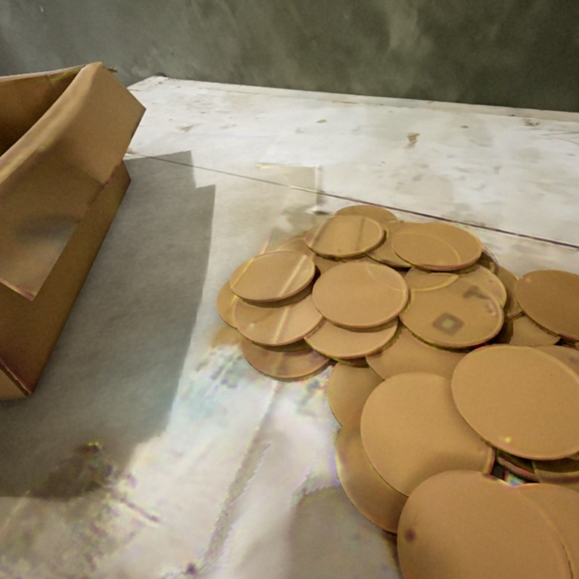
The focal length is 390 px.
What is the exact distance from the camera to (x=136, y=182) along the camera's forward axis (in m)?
0.393

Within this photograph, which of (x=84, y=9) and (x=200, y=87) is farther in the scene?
(x=84, y=9)

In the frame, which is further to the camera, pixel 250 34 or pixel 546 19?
pixel 250 34

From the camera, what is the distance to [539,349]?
190 mm

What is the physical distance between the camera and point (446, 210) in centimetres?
30.4

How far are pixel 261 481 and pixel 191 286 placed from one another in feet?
0.471

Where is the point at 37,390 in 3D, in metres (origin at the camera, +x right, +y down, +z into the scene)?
(-0.144, 0.058, 0.221)

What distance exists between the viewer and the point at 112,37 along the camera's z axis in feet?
2.254

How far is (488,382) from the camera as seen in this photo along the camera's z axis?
0.589 ft

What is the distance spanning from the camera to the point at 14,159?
0.693 ft

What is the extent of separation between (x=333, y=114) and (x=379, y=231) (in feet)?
0.833

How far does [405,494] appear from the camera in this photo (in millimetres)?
158

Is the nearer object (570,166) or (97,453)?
(97,453)

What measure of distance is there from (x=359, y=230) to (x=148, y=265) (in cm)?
16.1

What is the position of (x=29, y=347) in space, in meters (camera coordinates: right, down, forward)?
(-0.147, 0.033, 0.220)

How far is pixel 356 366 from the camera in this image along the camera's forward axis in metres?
0.208

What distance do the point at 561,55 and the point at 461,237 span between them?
11.52 inches
